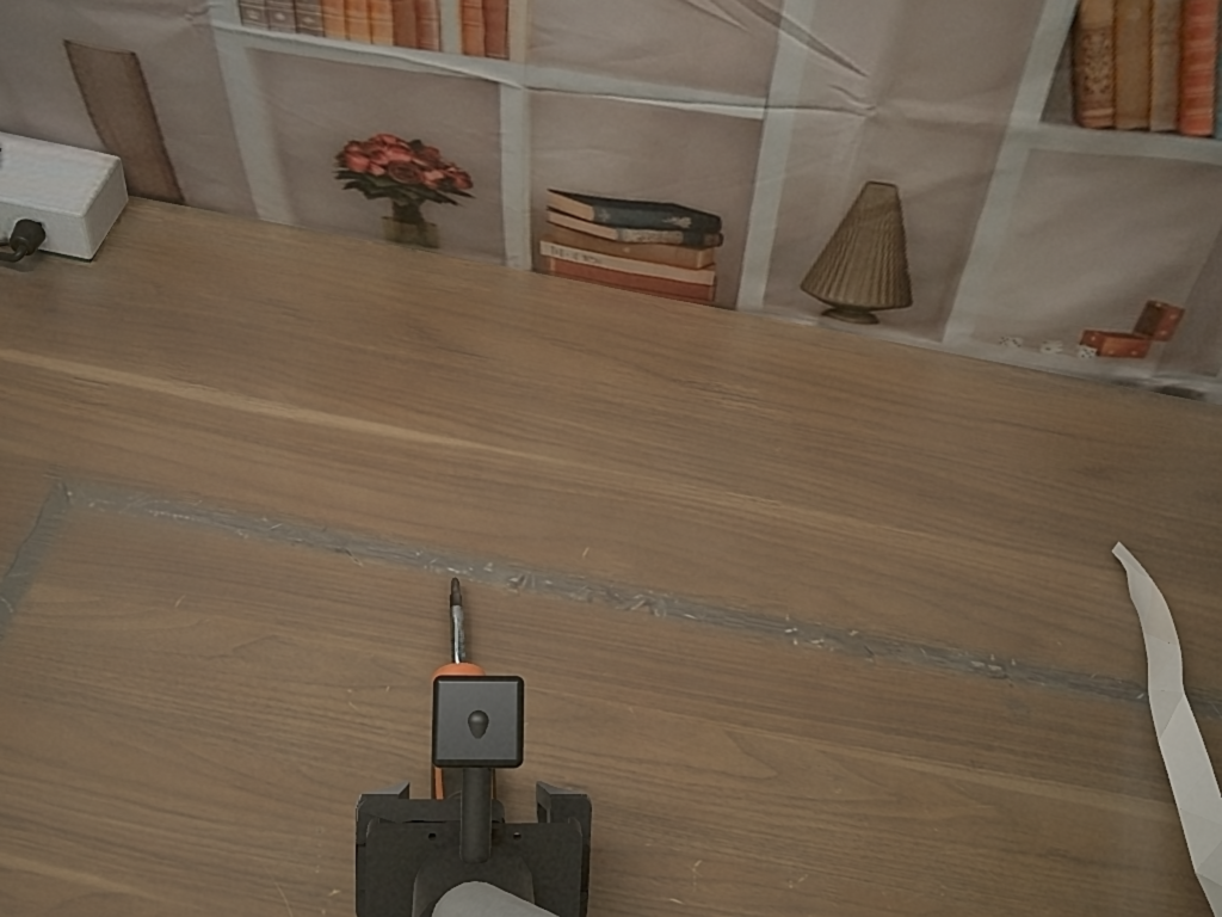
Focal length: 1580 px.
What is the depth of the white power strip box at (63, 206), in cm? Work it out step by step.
Real size ≈ 8.4 cm
Opposite edges: (63, 257), (64, 144)
Size in the image = √((64 - 63)² + (257 - 144)²) = 113 px
Distance = focal length × real size / size in the image = 1580 × 8.4 / 113 = 117.5 cm
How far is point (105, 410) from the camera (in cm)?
105.9
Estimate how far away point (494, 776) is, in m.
0.886
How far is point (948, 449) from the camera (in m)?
1.100
